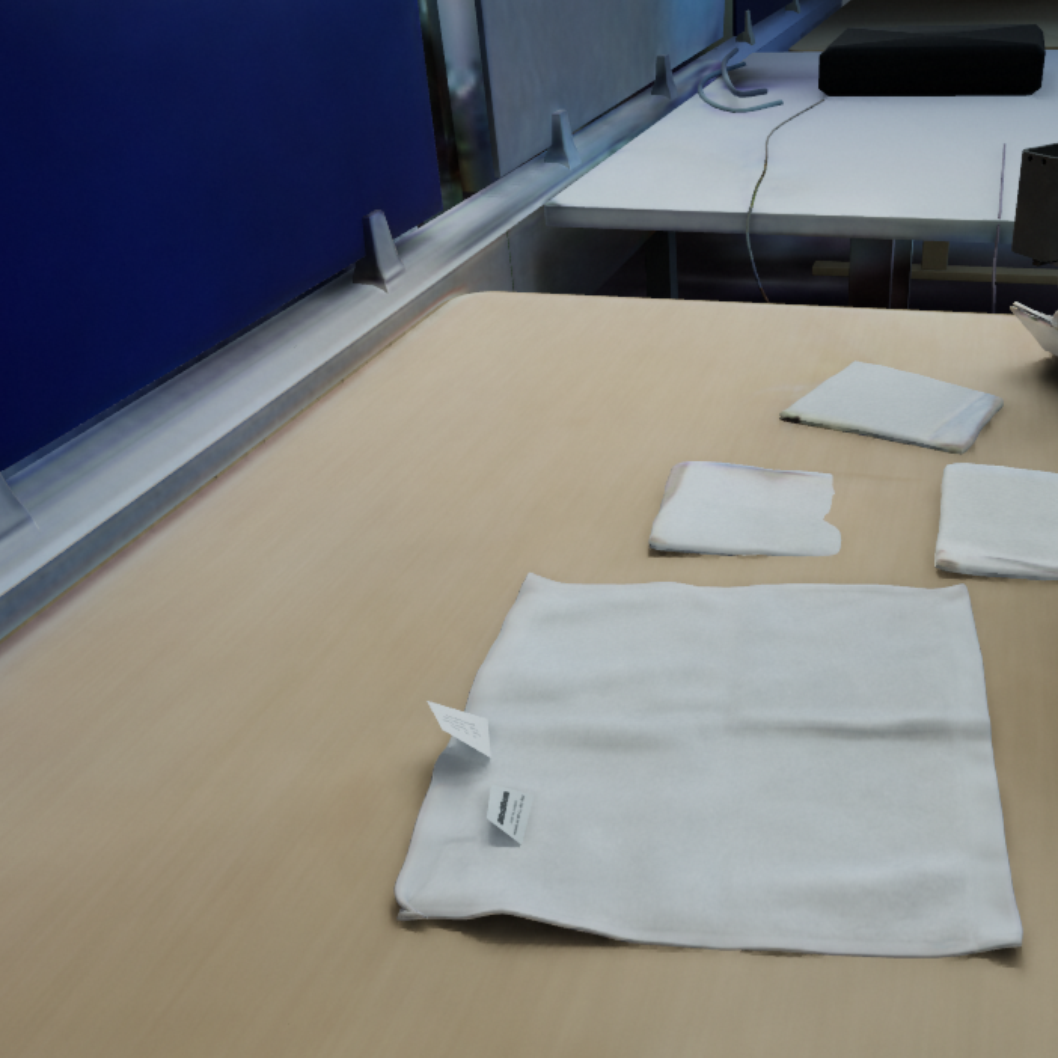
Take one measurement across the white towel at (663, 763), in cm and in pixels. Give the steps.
Real size ≈ 30.7 cm
Edge pixels: (437, 758), (996, 772)
Apparent size = sqrt((996 - 437)^2 + (772 - 758)^2) = 559 px
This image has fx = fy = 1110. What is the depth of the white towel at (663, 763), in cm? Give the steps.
Depth = focal length * real size / apparent size = 1110 * 30.7 / 559 = 61.0 cm
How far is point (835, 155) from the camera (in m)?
1.732
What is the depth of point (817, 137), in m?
1.858
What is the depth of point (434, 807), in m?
0.592
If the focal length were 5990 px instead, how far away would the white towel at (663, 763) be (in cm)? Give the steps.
Depth = focal length * real size / apparent size = 5990 * 30.7 / 559 = 329.0 cm
